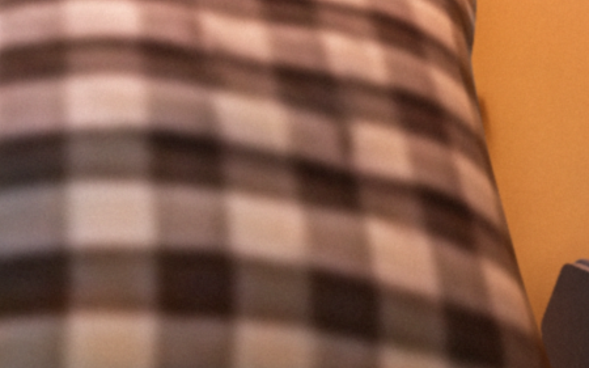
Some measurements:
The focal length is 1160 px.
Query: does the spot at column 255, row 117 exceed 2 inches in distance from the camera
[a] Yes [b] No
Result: [a]
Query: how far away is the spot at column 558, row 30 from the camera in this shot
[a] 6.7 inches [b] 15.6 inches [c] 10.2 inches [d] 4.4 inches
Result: [a]
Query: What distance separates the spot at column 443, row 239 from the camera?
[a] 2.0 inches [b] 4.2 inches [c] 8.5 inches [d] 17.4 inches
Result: [b]
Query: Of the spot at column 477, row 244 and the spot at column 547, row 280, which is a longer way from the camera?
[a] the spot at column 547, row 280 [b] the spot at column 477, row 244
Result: [a]
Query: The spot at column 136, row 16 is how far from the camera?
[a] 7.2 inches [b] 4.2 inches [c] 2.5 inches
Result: [b]
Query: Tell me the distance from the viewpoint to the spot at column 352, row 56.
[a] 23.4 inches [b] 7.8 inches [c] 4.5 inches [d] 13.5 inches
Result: [c]
